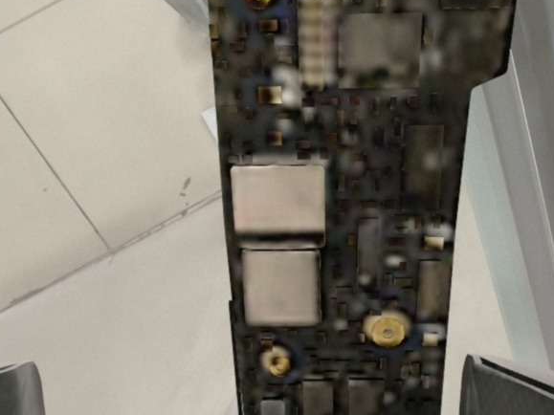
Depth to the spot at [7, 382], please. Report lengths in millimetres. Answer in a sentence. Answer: The spot at [7, 382] sits 66 mm from the camera.
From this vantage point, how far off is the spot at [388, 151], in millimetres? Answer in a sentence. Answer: Relative to the camera, the spot at [388, 151] sits at a depth of 84 mm.
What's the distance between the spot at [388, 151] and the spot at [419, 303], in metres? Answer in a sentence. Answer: The straight-line distance between the spot at [388, 151] and the spot at [419, 303] is 0.027 m.
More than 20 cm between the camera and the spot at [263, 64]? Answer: No
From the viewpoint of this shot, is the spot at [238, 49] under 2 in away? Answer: No
